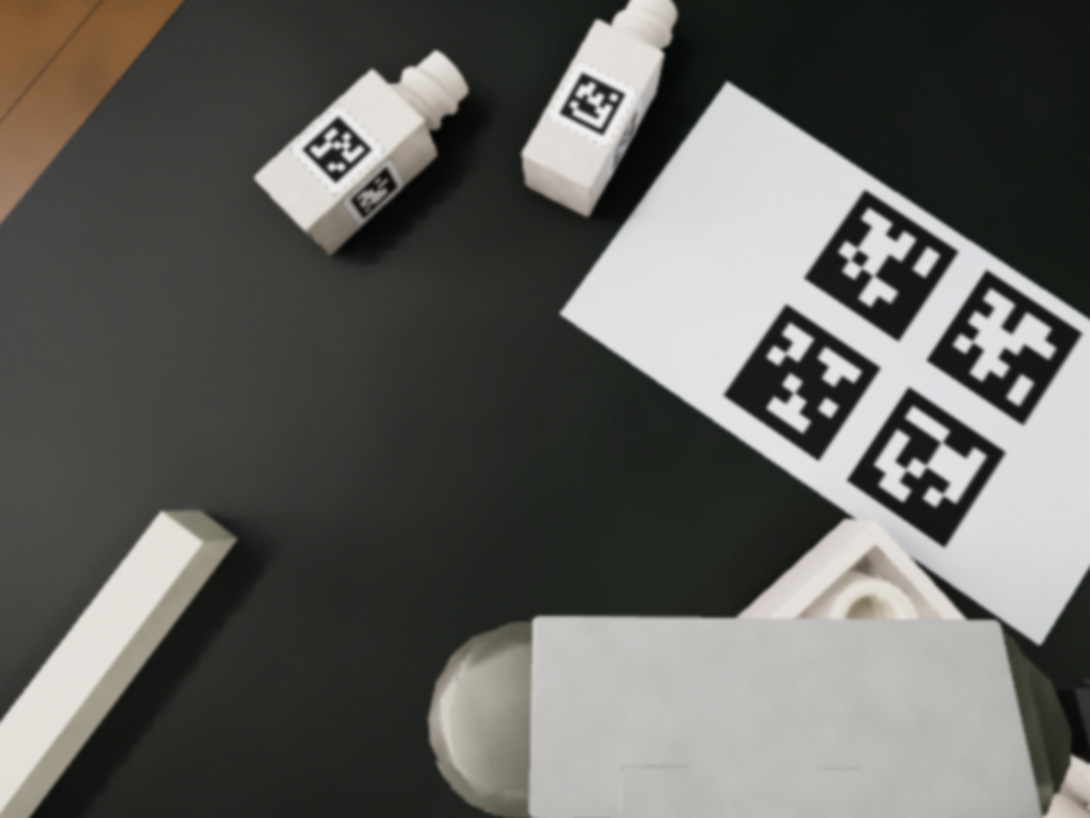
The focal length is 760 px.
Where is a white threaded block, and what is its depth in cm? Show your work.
Location: (368, 173)
Edge pixels: (291, 216), (454, 65)
Size in pixels = sqrt((454 - 291)^2 + (216 - 65)^2) = 222 px
Real size ≈ 8.7 cm
Depth = focal length * real size / size in pixels = 760 * 8.7 / 222 = 29.8 cm
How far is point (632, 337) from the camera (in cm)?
31.2
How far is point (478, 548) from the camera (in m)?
0.303
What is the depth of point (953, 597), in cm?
30.1
